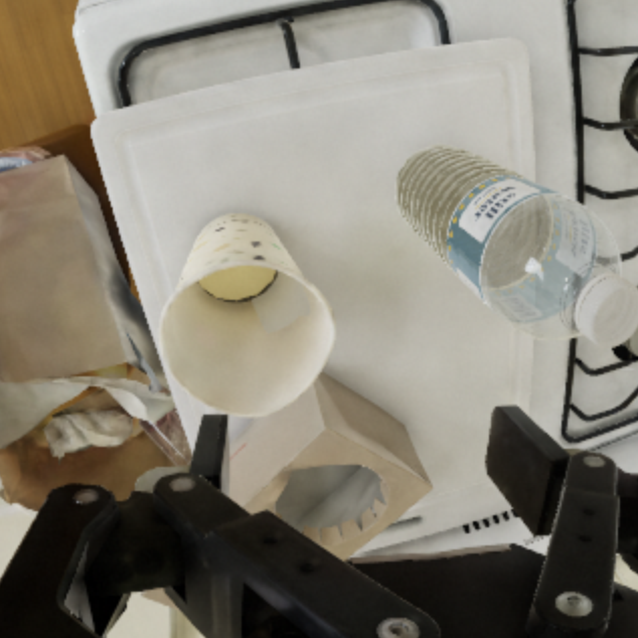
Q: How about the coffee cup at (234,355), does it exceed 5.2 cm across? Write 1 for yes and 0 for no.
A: 1
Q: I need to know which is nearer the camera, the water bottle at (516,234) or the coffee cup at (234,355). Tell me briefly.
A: The water bottle is closer.
